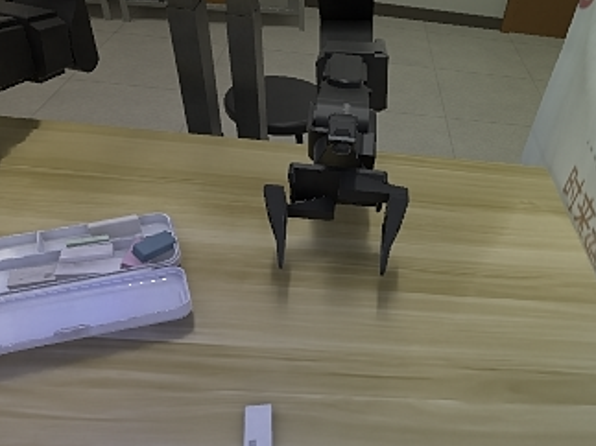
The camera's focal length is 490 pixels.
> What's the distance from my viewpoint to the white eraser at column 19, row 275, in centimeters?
The camera's distance to the white eraser at column 19, row 275 comes out to 57 centimeters.
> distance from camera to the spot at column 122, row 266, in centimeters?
The camera is separated from the spot at column 122, row 266 by 57 centimeters.
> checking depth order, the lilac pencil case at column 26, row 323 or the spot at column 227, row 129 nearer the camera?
When the lilac pencil case at column 26, row 323 and the spot at column 227, row 129 are compared by distance to the camera, the closer is the lilac pencil case at column 26, row 323.
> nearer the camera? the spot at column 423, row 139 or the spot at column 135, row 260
In this photo, of the spot at column 423, row 139 and the spot at column 135, row 260, the one closer to the camera is the spot at column 135, row 260.
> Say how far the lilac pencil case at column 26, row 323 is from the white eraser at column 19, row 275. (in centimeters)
The actual distance between the lilac pencil case at column 26, row 323 and the white eraser at column 19, row 275 is close to 8 centimeters.
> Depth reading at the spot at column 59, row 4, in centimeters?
The estimated depth of the spot at column 59, row 4 from the camera is 85 centimeters.
